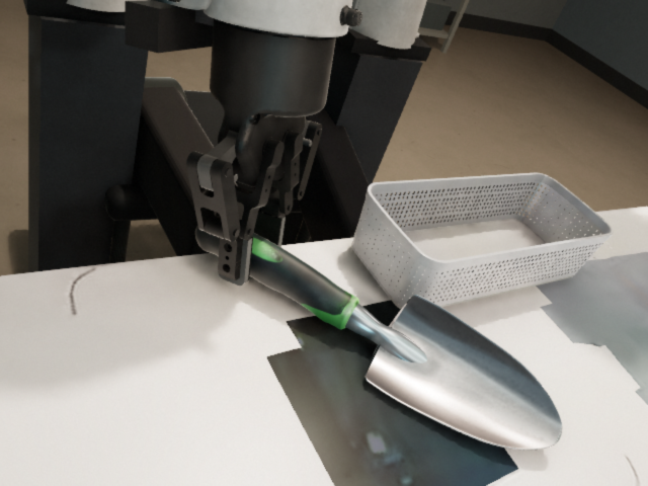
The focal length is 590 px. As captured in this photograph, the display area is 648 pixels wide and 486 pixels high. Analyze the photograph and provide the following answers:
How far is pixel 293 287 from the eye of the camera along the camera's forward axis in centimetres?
41.0

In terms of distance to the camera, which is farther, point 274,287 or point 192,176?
point 274,287

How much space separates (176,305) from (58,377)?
9.0cm

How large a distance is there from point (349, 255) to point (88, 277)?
0.684ft

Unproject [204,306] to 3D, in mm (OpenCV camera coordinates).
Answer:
(-83, 44, 405)

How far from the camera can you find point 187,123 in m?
0.948

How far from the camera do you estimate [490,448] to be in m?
0.385

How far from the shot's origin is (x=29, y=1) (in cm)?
74.7

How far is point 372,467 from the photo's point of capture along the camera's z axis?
34.7 centimetres

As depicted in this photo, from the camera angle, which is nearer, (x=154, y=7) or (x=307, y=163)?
(x=154, y=7)

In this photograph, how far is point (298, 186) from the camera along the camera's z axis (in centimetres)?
44.3

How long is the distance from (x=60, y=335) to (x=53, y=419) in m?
0.058

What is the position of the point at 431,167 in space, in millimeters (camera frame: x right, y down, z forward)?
(439, -307, 2398)

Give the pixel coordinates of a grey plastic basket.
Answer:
[415,256]

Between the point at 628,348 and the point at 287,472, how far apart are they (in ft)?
1.134

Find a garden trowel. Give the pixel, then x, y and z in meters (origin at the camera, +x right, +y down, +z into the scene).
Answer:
[472, 386], at (0.101, 0.098, 0.403)

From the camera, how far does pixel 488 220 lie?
23.84 inches

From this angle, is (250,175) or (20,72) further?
(20,72)

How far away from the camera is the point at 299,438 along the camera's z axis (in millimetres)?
347
